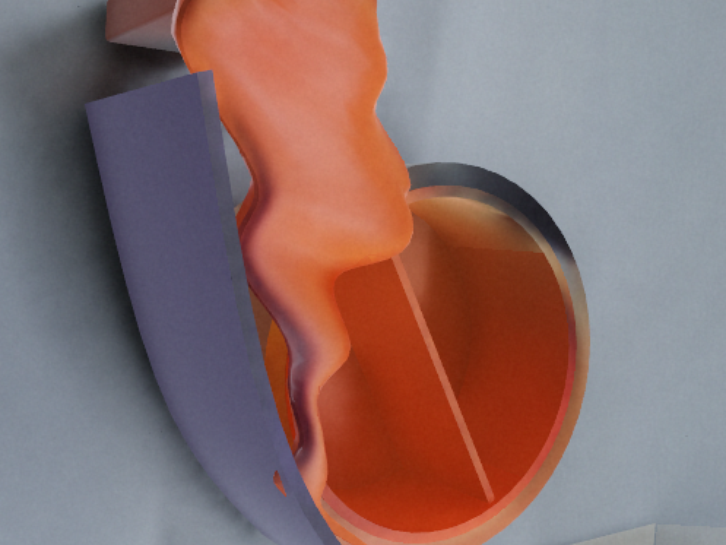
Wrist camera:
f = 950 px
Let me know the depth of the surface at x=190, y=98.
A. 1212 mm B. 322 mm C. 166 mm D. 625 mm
C
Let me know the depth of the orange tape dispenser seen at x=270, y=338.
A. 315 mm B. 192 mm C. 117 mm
B
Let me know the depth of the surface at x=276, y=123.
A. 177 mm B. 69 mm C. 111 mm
A
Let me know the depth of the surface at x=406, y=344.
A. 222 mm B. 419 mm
A
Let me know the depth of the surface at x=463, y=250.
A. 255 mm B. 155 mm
A
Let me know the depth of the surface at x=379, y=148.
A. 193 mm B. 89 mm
A
